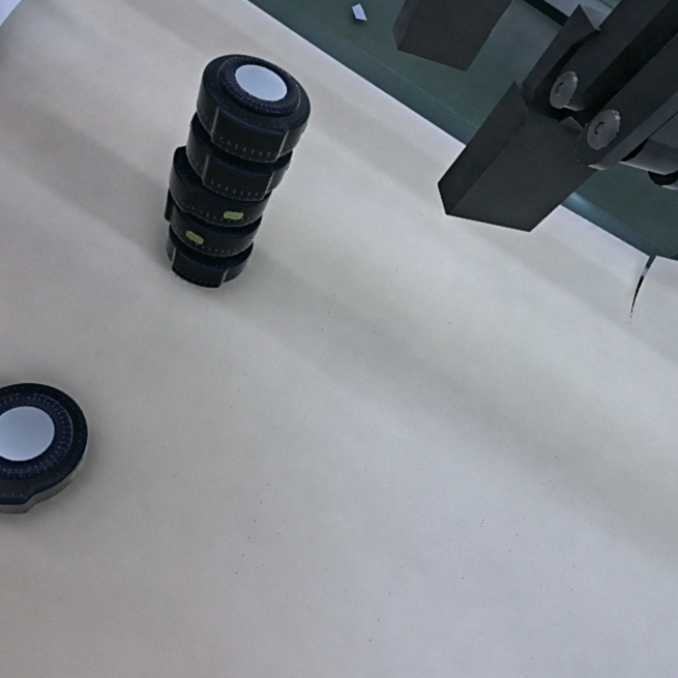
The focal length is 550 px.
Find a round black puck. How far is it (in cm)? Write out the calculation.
Position in the image: (42, 440)
Opposite edges: (20, 383), (20, 514)
Size in the image = 514 − 383 = 131 px
True size ≈ 3.2 cm
Depth = focal length × true size ÷ size in the image = 550 × 3.2 ÷ 131 = 13.4 cm
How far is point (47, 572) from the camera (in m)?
0.131
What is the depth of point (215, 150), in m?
0.147
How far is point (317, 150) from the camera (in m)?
0.251
